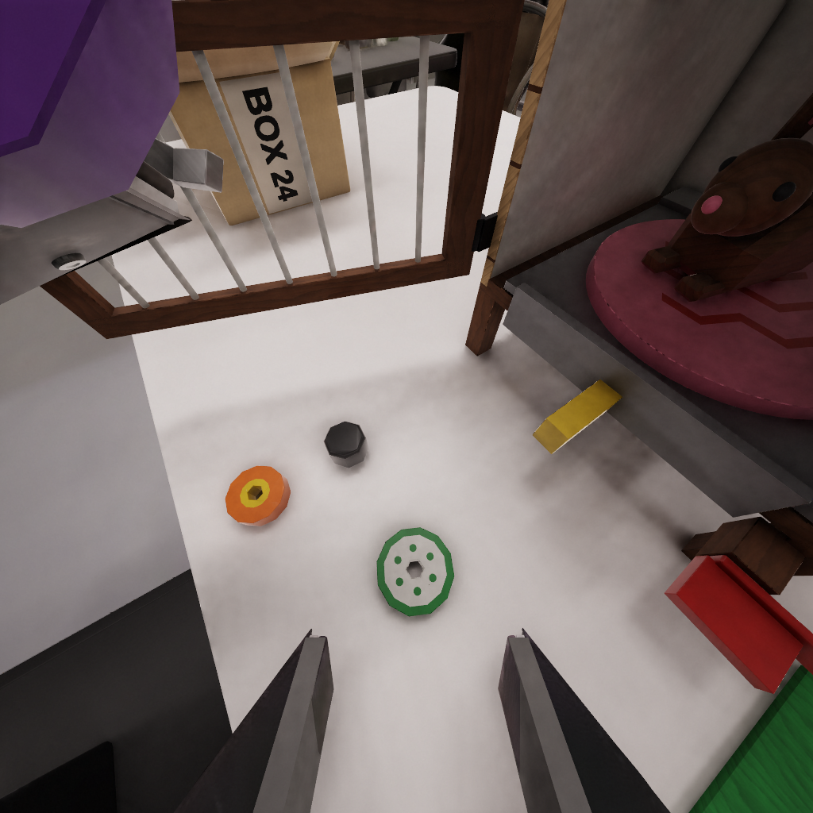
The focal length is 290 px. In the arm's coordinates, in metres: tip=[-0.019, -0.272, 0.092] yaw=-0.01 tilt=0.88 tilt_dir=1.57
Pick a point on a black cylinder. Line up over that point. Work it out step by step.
Black cylinder: pixel (344, 443)
Where the gripper would land: (413, 631)
Offset right in the image: about -0.038 m
Offset up in the image: about 0.086 m
Image right, in the arm's axes = (cos(yaw), sin(yaw)) = (cos(-0.01), sin(-0.01)) = (1.000, -0.010)
Image up, in the arm's axes = (-sin(yaw), cos(yaw)) = (0.010, 1.000)
Move = offset right * image right + offset up * image up = -0.038 * (1.000, -0.010) + 0.086 * (0.010, 1.000) = (-0.037, 0.086) m
Target = tip + move = (-0.019, -0.272) + (-0.037, 0.086) = (-0.056, -0.186) m
Length of the move = sqrt((-0.037)^2 + 0.086^2) = 0.094 m
Lined up to begin with (within 0.02 m)? 0.094 >= 0.02, so no
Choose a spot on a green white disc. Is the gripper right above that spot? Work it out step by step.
Green white disc: pixel (408, 549)
Where the gripper would land: (413, 631)
Offset right in the image: about -0.003 m
Offset up in the image: about 0.034 m
Image right, in the arm's axes = (cos(yaw), sin(yaw)) = (cos(-0.01), sin(-0.01)) = (1.000, -0.010)
Image up, in the arm's axes = (-sin(yaw), cos(yaw)) = (0.010, 1.000)
Move = offset right * image right + offset up * image up = -0.003 * (1.000, -0.010) + 0.034 * (0.010, 1.000) = (-0.003, 0.034) m
Target = tip + move = (-0.019, -0.272) + (-0.003, 0.034) = (-0.022, -0.238) m
Length of the move = sqrt((-0.003)^2 + 0.034^2) = 0.034 m
Lined up (within 0.02 m)? 0.034 >= 0.02, so no
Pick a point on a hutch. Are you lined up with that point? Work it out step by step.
Hutch: pixel (655, 147)
Where the gripper would land: (413, 631)
Offset right in the image: about 0.139 m
Offset up in the image: about 0.235 m
Image right, in the arm's axes = (cos(yaw), sin(yaw)) = (cos(-0.01), sin(-0.01)) = (1.000, -0.010)
Image up, in the arm's axes = (-sin(yaw), cos(yaw)) = (0.010, 1.000)
Move = offset right * image right + offset up * image up = 0.139 * (1.000, -0.010) + 0.235 * (0.010, 1.000) = (0.141, 0.234) m
Target = tip + move = (-0.019, -0.272) + (0.141, 0.234) = (0.122, -0.038) m
Length of the move = sqrt(0.141^2 + 0.234^2) = 0.273 m
Lined up (within 0.02 m)? 0.273 >= 0.02, so no
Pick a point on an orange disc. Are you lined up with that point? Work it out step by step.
Orange disc: pixel (254, 514)
Where the gripper would land: (413, 631)
Offset right in the image: about -0.082 m
Offset up in the image: about 0.049 m
Image right, in the arm's axes = (cos(yaw), sin(yaw)) = (cos(-0.01), sin(-0.01)) = (1.000, -0.010)
Image up, in the arm's axes = (-sin(yaw), cos(yaw)) = (0.010, 1.000)
Move = offset right * image right + offset up * image up = -0.082 * (1.000, -0.010) + 0.049 * (0.010, 1.000) = (-0.082, 0.050) m
Target = tip + move = (-0.019, -0.272) + (-0.082, 0.050) = (-0.101, -0.222) m
Length of the move = sqrt((-0.082)^2 + 0.050^2) = 0.096 m
Lined up (within 0.02 m)? 0.096 >= 0.02, so no
